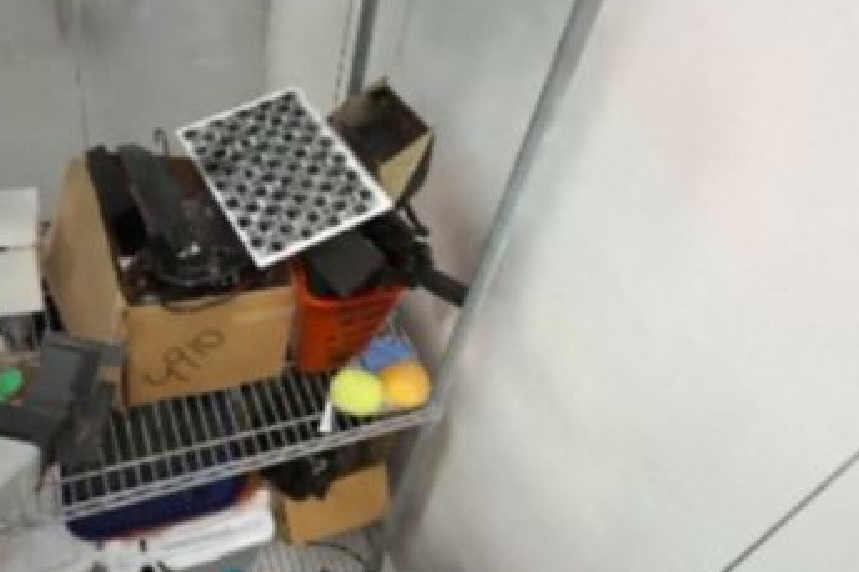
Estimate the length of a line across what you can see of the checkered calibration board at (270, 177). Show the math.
Physical size ≈ 20.1 cm
Opposite edges: (222, 207), (339, 135)
Size in the image = √((339 − 222)² + (207 − 135)²) = 137 px
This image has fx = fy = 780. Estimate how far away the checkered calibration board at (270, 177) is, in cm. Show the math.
Depth = focal length × physical size / size in the image = 780 × 20.1 / 137 = 114.4 cm
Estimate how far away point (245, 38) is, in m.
1.914
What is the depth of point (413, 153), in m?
1.122
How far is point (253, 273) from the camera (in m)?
1.115
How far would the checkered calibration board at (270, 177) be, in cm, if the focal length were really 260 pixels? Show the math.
Depth = focal length × physical size / size in the image = 260 × 20.1 / 137 = 38.1 cm
